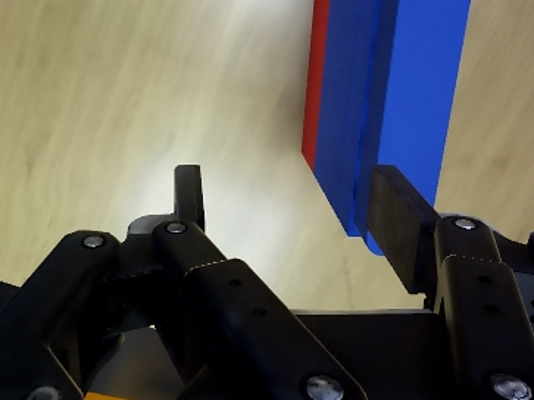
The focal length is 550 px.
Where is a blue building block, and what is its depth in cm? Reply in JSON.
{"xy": [393, 137], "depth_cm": 22.9}
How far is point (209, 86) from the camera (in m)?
0.359
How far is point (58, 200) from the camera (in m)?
0.385
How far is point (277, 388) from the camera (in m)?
0.076
